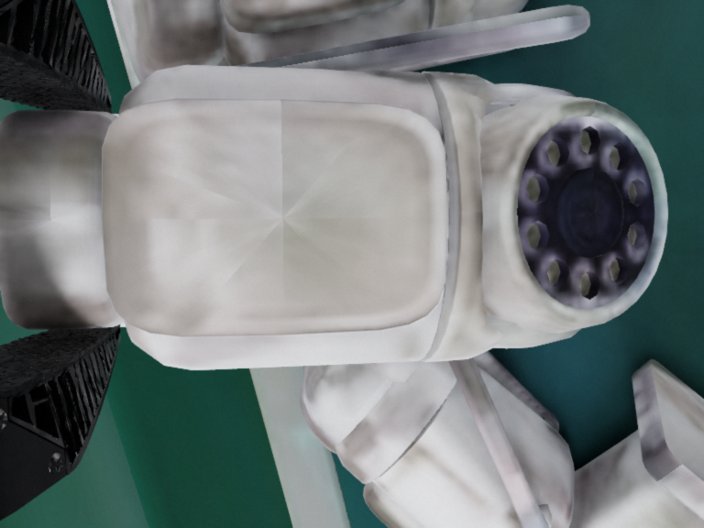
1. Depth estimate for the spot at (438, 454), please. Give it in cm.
Roughly 27.8 centimeters
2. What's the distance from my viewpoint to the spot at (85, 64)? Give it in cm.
Roughly 16.0 centimeters
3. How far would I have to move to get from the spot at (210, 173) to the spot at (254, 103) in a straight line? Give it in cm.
Roughly 1.8 centimeters
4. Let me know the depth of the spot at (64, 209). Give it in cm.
Roughly 14.1 centimeters
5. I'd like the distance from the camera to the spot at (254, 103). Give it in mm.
Roughly 132 millimeters
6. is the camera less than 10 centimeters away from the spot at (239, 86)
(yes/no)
No
